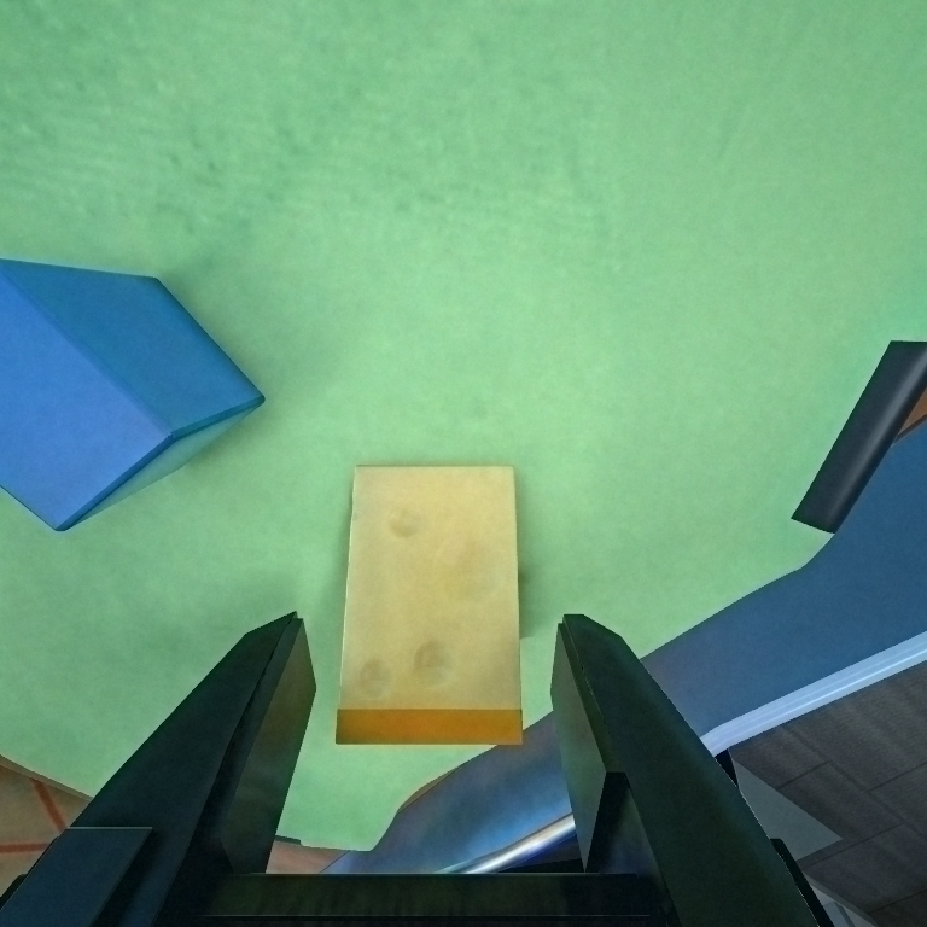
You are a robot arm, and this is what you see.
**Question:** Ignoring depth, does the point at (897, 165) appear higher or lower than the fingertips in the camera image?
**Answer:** higher

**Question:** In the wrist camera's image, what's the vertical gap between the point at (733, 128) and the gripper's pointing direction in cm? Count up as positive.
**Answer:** 9.8

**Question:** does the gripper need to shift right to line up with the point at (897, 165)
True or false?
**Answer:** true

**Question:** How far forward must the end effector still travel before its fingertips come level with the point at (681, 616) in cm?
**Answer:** 1.7

